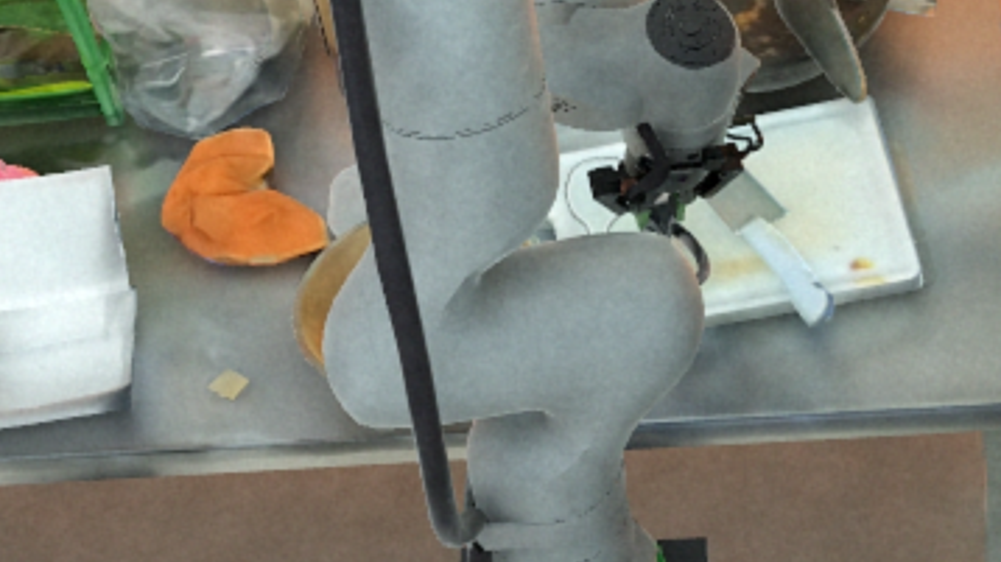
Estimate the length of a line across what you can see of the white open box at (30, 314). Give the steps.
Actual size ≈ 23.2 cm
Endpoints: (9, 179), (48, 422)
Size in pixels = √((48 - 9)² + (422 - 179)²) = 246 px
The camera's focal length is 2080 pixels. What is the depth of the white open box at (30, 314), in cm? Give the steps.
Depth = focal length · actual size / size in pixels = 2080 · 23.2 / 246 = 196.2 cm
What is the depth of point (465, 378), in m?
1.361
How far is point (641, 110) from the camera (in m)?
1.636
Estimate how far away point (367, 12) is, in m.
1.253
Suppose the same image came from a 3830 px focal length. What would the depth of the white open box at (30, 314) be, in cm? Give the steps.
Depth = focal length · actual size / size in pixels = 3830 · 23.2 / 246 = 361.2 cm
